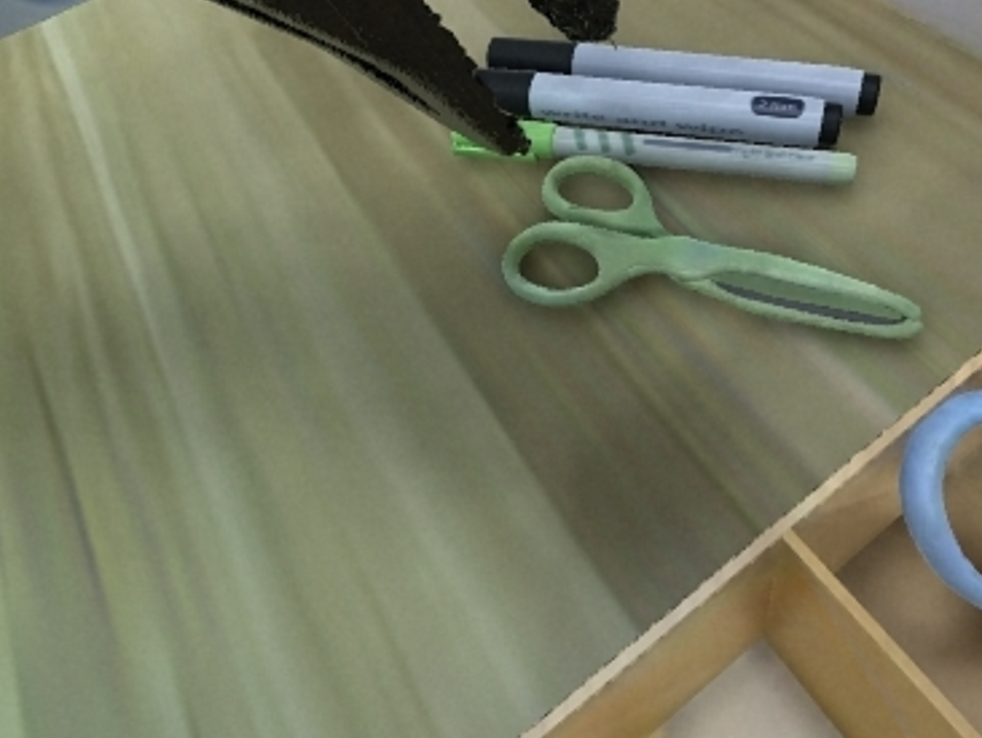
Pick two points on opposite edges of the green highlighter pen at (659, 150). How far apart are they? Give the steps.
True span ≈ 10.3 cm
Edge pixels: (552, 140), (855, 170)
Apparent span = √((855 - 552)² + (170 - 140)²) = 304 px
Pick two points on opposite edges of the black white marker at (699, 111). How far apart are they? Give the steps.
True span ≈ 11.0 cm
Edge pixels: (528, 96), (842, 124)
Apparent span = √((842 - 528)² + (124 - 96)²) = 315 px
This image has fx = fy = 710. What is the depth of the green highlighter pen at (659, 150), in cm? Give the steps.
Distance from the camera = focal length · true span / apparent span = 710 · 10.3 / 304 = 24.1 cm
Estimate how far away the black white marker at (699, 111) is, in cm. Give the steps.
Distance from the camera = focal length · true span / apparent span = 710 · 11.0 / 315 = 24.8 cm
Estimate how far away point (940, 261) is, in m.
0.219
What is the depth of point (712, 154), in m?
0.240
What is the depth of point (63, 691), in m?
0.182
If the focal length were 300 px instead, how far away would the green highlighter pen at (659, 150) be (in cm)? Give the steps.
Distance from the camera = focal length · true span / apparent span = 300 · 10.3 / 304 = 10.2 cm
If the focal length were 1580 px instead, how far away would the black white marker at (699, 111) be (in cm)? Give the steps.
Distance from the camera = focal length · true span / apparent span = 1580 · 11.0 / 315 = 55.2 cm
